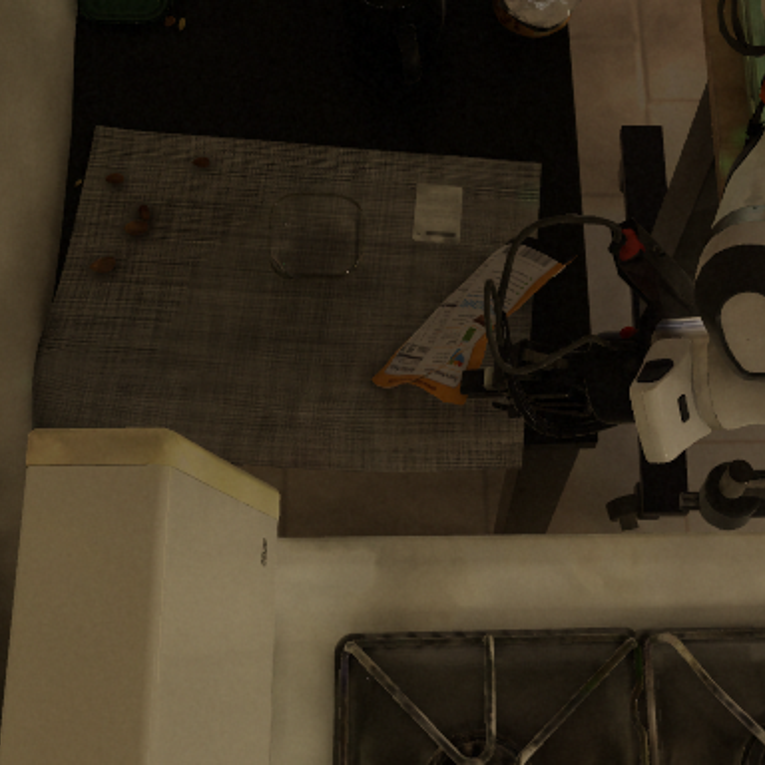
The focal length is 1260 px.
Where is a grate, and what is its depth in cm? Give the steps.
Location: (489, 648)
Endpoints: (494, 636), (494, 752)
Apparent size = 752 − 636 = 116 px
Physical size ≈ 8.1 cm
Depth = focal length × physical size ÷ apparent size = 1260 × 8.1 ÷ 116 = 88.0 cm
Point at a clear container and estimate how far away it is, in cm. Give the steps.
Location: (301, 222)
Endpoints: (267, 237), (366, 237)
Apparent size = 366 − 267 = 99 px
Physical size ≈ 9.2 cm
Depth = focal length × physical size ÷ apparent size = 1260 × 9.2 ÷ 99 = 117.1 cm
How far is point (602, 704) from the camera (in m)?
0.944
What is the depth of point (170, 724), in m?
0.658
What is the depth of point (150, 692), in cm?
64.6
